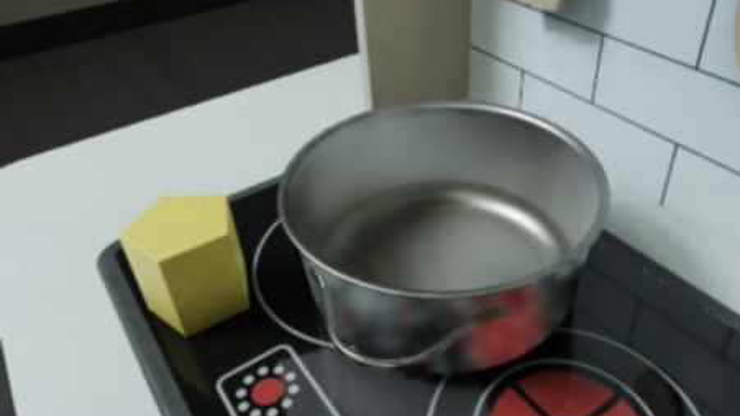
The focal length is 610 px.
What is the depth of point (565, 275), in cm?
19.9
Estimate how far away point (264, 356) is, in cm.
22.5
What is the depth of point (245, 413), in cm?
20.6
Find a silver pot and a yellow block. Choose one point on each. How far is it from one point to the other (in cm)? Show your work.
Silver pot: pixel (432, 233), depth ~ 27.7 cm
Yellow block: pixel (196, 264), depth ~ 21.9 cm
Difference across the image ~ 8.7 cm
Depth difference = 27.7 - 21.9 = 5.8 cm
Straight-line distance = sqrt(difference across the image**2 + depth difference**2) = sqrt(8.7**2 + 5.8**2) = 10.5 cm
